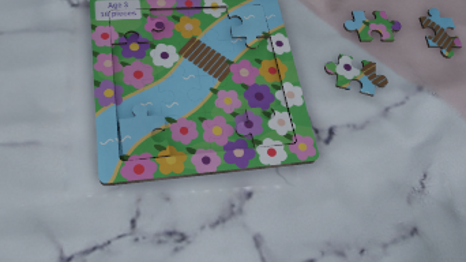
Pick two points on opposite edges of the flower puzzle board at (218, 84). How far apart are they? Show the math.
Actual size: about 14.8 cm
Opposite edges: (94, 91), (299, 80)
Size in pixels = sqrt((299 - 94)^2 + (91 - 80)^2) = 205 px
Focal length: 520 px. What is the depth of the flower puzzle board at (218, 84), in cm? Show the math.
Distance = focal length * actual size / size in pixels = 520 * 14.8 / 205 = 37.5 cm
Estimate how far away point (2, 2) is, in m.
0.384
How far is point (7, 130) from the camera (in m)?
0.336
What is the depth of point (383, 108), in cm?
39.4
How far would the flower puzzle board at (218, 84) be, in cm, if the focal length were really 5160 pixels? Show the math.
Distance = focal length * actual size / size in pixels = 5160 * 14.8 / 205 = 372.5 cm
